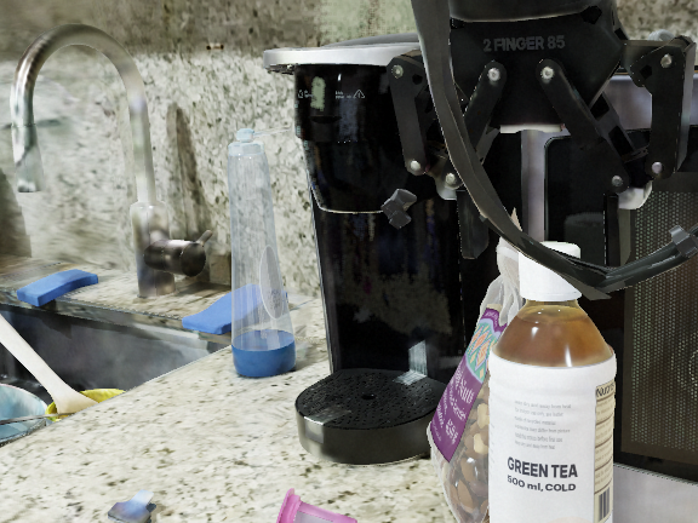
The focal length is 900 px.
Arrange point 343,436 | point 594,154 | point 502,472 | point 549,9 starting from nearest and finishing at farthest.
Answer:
point 549,9, point 594,154, point 502,472, point 343,436

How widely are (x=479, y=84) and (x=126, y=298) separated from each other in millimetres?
879

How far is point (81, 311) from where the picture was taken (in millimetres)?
1192

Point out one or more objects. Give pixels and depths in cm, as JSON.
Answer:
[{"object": "clear bottle", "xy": [269, 325], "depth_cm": 87.0}, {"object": "tea bottle", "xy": [560, 477], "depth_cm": 43.8}, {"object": "blue sponge", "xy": [56, 283], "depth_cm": 124.7}]

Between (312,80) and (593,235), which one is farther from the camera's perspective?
(312,80)

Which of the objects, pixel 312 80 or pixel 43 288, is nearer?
pixel 312 80

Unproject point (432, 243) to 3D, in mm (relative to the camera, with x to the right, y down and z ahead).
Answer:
(68, -14, 735)

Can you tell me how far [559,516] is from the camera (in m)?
0.442

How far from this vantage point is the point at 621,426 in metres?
0.483

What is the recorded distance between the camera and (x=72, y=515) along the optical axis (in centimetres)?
64.0

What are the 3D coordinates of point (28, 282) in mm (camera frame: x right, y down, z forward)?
(-460, 30, 1322)

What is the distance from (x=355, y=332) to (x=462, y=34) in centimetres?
42.0

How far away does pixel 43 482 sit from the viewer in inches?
27.29

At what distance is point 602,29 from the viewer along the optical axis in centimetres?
37.7

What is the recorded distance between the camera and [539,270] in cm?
43.3

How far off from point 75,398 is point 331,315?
39.6 cm

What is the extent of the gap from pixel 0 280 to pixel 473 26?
3.632 ft

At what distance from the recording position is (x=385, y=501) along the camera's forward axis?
626 mm
